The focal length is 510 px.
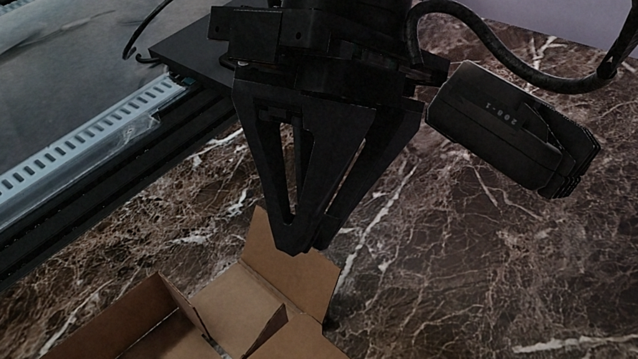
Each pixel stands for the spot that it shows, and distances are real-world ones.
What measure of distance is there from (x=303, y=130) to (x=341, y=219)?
0.050 m

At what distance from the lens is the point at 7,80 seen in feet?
1.983

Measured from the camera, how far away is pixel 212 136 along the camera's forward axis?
19.67 inches

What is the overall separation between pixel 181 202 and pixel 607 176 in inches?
14.03

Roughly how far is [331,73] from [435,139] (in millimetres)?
300

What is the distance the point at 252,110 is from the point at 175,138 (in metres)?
0.299

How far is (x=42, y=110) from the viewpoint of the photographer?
0.553 metres

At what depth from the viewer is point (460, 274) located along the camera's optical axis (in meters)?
0.363

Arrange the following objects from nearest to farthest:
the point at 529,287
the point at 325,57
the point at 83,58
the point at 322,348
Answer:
the point at 325,57
the point at 322,348
the point at 529,287
the point at 83,58

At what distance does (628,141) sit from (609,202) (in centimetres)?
8.1

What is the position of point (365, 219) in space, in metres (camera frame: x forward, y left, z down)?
(0.407, -0.037, 0.032)

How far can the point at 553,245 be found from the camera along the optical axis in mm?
373

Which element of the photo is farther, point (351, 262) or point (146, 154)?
point (146, 154)

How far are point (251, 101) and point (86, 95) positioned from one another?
417 mm

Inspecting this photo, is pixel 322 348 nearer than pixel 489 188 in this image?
Yes

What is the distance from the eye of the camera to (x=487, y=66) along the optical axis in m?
0.539

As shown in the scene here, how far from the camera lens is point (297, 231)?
0.228m

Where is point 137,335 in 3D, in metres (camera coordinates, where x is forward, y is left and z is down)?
(0.344, 0.123, 0.105)

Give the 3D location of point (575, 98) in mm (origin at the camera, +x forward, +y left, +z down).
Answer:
(489, -247, -78)

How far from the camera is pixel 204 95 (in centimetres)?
54.8

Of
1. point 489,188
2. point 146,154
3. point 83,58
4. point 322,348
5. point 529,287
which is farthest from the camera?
point 83,58

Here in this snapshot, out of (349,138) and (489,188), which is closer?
(349,138)

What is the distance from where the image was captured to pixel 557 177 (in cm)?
16.1
